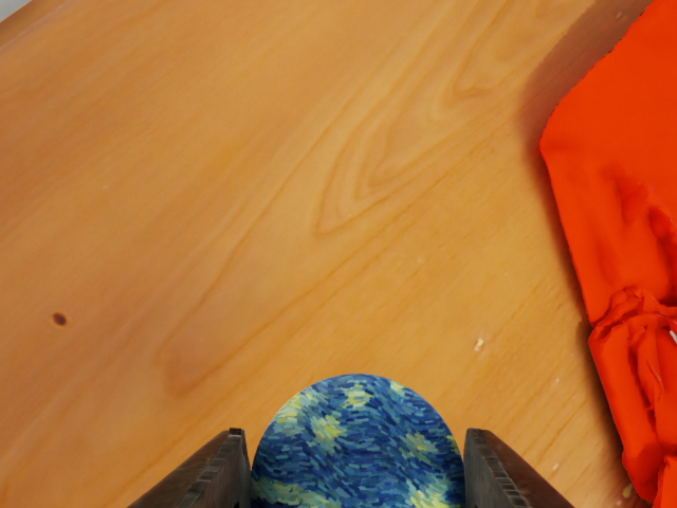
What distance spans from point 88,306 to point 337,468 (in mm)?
163

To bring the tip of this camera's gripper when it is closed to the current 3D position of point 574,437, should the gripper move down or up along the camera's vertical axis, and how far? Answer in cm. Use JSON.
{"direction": "down", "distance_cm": 3.5}

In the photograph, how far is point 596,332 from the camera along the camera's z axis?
0.19 m

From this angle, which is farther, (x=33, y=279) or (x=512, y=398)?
(x=33, y=279)

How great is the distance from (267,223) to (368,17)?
0.13 meters

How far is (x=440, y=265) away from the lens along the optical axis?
0.21 metres

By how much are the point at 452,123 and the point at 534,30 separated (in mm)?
73

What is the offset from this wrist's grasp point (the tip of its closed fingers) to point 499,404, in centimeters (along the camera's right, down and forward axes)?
(6.4, 2.2, 9.6)

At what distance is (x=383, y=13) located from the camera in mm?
245

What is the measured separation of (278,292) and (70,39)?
0.584 feet

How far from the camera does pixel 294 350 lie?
20.0 cm

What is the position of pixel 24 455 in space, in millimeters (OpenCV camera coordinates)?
(-128, 83, 193)

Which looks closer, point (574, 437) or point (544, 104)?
point (574, 437)

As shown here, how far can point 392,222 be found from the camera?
0.21 meters

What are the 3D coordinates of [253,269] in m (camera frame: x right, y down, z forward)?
(-0.039, 0.007, 0.210)

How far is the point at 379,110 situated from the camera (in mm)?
229

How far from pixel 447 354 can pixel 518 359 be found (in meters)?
0.03

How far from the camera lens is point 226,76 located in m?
0.24

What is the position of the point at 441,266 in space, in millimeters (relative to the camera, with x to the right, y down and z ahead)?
(47, 6, 207)

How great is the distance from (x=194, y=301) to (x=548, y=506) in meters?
0.17

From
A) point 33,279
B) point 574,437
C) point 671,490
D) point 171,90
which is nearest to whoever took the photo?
point 671,490

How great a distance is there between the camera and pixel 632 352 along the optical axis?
187mm

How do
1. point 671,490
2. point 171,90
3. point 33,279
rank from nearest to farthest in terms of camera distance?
point 671,490 → point 33,279 → point 171,90

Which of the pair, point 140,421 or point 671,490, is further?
point 140,421

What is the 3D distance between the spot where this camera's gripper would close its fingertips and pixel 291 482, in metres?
0.01

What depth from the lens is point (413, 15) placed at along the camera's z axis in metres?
0.24

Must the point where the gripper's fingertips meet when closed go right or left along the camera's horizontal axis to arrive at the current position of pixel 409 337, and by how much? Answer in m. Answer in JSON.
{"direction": "right", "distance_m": 0.027}
